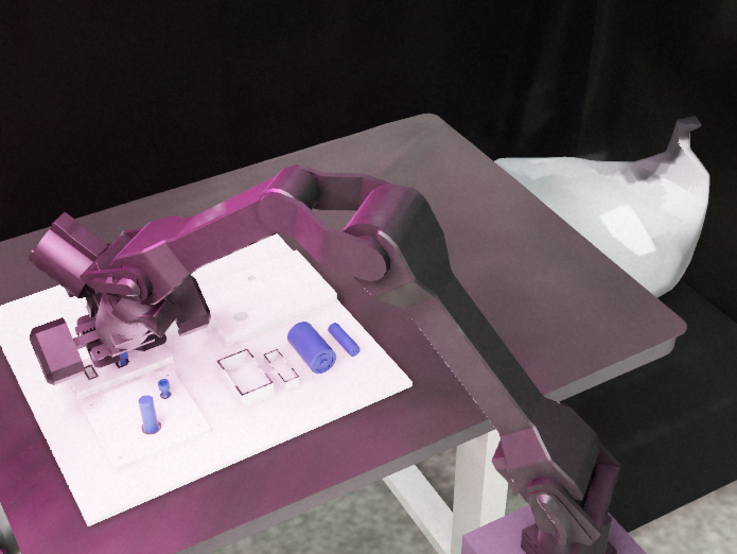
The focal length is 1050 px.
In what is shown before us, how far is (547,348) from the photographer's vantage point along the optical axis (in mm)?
1222

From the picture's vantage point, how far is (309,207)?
852mm

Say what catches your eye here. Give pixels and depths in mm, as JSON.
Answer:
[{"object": "large blue cylinder", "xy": [319, 358], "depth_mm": 1170}]

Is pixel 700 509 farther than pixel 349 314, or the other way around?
pixel 700 509

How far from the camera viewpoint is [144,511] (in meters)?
1.040

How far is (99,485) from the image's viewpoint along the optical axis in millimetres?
1059

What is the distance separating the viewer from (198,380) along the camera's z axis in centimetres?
117.9

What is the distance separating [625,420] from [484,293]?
0.670m

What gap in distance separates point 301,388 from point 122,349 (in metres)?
0.206

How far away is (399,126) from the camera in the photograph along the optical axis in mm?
1620

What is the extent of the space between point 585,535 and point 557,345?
359 millimetres

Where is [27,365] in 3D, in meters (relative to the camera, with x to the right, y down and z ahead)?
(-0.397, 0.103, 1.202)

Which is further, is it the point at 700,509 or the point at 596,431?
the point at 700,509

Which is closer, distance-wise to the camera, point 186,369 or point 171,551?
point 171,551

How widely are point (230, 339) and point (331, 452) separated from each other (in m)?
0.206

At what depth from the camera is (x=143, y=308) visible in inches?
38.98

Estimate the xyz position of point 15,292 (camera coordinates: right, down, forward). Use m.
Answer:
(-0.450, 0.019, 1.318)

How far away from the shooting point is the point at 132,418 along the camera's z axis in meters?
1.122
